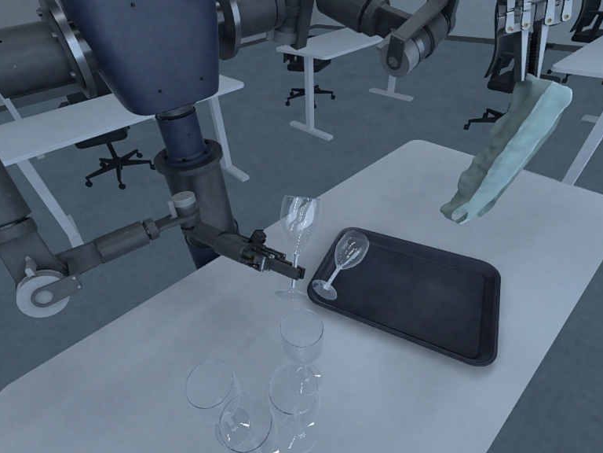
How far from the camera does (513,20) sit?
18.19 inches

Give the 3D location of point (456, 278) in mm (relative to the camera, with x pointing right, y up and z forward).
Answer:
(388, -132, 828)

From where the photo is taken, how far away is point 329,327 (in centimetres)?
73.3

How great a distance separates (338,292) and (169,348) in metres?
0.425

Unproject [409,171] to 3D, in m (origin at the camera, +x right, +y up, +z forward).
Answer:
(0.402, 0.206, 1.222)

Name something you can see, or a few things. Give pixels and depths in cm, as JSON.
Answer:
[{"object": "clear wine glass", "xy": [300, 227], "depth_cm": 57.2}, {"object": "green cloth", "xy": [526, 138], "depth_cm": 51.1}]

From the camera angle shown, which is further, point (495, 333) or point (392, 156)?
point (392, 156)

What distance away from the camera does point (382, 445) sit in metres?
0.559

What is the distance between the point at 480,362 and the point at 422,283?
22.1cm

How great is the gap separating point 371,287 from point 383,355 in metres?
0.177

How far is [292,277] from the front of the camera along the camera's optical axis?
1.974ft

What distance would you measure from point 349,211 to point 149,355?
2.336 feet

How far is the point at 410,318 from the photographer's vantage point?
2.439 feet

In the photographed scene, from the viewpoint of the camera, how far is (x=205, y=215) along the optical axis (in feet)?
2.867

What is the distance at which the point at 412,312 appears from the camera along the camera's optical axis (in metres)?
0.756

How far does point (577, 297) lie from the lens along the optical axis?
78.1 cm

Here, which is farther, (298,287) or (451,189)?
(451,189)

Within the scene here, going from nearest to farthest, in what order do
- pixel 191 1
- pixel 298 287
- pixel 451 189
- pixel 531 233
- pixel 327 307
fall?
pixel 191 1
pixel 327 307
pixel 298 287
pixel 531 233
pixel 451 189
